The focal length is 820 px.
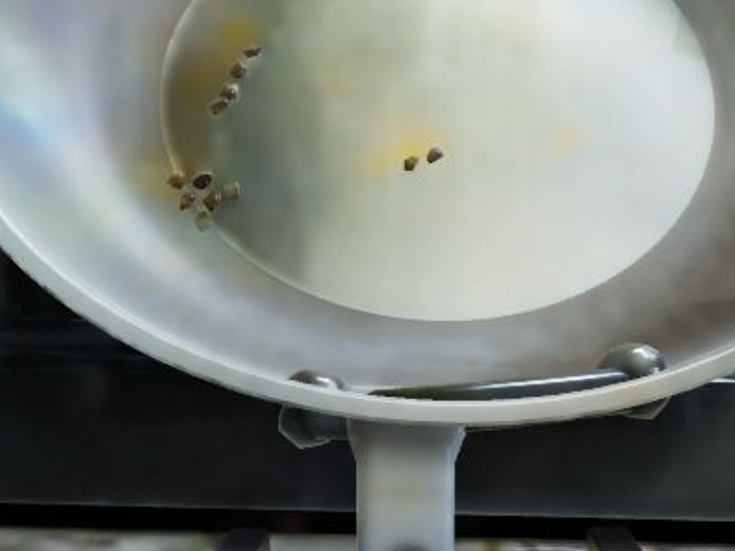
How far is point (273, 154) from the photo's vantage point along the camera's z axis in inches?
9.69

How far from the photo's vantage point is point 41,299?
28.1 cm

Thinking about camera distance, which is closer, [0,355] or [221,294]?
[221,294]

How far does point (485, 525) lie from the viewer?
25.0cm

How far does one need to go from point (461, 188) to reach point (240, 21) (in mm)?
97

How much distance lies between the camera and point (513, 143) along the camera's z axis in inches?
9.67

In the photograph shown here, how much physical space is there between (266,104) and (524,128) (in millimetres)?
80

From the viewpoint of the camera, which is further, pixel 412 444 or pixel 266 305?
pixel 266 305

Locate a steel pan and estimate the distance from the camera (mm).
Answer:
(702, 73), 257 mm

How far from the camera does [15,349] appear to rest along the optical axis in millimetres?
243

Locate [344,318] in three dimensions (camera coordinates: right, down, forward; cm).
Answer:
(-0.6, 1.1, 21.9)

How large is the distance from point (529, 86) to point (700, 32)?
0.064m

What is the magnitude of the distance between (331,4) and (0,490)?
177 millimetres

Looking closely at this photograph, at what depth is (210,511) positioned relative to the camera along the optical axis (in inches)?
10.07

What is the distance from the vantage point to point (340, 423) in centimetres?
16.2

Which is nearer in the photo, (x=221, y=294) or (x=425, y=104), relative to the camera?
(x=221, y=294)

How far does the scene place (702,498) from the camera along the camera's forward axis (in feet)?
0.699

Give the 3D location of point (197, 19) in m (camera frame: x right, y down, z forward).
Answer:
(-0.056, -0.085, 0.274)
